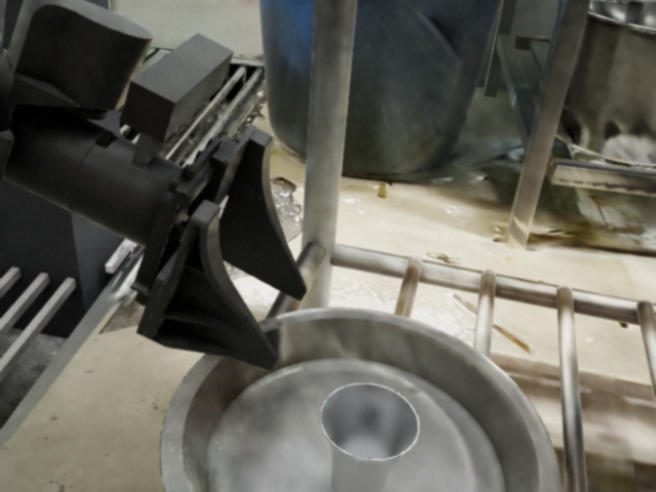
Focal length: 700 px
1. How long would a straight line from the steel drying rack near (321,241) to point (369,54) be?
384 millimetres.
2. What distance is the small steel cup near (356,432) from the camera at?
475 millimetres.
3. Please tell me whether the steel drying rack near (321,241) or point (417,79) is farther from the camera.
Point (417,79).
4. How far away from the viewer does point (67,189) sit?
419 millimetres.
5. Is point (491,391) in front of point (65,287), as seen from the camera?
Yes.
